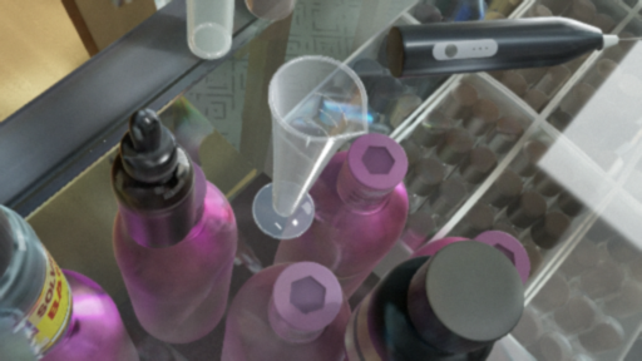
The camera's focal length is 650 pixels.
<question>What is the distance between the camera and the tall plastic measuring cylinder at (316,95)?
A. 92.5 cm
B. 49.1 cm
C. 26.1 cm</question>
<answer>C.</answer>
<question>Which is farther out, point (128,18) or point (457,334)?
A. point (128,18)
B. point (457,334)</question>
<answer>A.</answer>
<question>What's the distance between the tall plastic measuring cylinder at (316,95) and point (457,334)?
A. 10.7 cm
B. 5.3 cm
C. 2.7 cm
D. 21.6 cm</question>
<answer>A.</answer>
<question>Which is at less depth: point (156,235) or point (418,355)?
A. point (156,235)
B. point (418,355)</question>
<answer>B.</answer>
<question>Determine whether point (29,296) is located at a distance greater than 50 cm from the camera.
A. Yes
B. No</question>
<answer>B.</answer>
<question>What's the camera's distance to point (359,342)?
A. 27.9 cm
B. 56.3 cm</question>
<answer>A.</answer>
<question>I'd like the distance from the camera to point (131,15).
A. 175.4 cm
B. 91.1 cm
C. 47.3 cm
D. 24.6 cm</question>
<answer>C.</answer>
